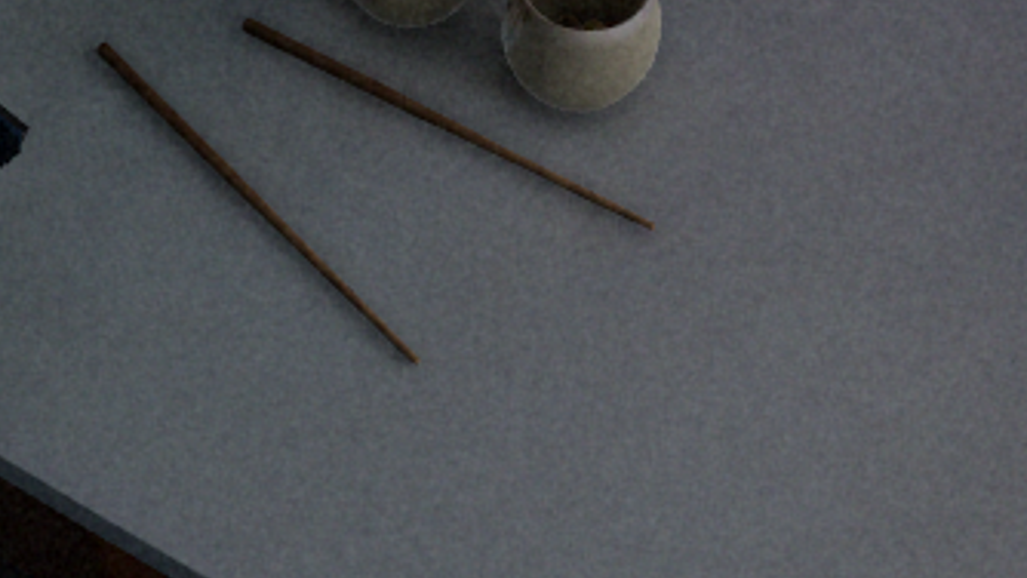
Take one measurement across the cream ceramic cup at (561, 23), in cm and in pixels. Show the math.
Physical size ≈ 7.7 cm
Edge pixels: (501, 23), (661, 23)
Size in the image = 661 − 501 = 160 px
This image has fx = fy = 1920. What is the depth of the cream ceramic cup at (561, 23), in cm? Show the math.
Depth = focal length × physical size / size in the image = 1920 × 7.7 / 160 = 92.4 cm
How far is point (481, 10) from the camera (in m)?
1.001
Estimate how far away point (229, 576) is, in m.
0.842
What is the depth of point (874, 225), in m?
0.922
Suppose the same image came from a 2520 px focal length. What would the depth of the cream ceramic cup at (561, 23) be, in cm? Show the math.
Depth = focal length × physical size / size in the image = 2520 × 7.7 / 160 = 121.3 cm
